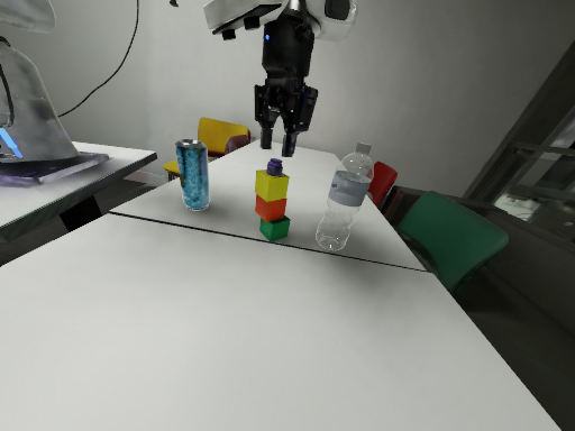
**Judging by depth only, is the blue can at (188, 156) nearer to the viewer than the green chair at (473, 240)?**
Yes.

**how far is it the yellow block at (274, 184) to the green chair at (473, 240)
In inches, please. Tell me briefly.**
Straight line: 32.6 inches.

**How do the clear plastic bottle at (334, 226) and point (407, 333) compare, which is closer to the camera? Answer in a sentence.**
Point (407, 333) is in front.

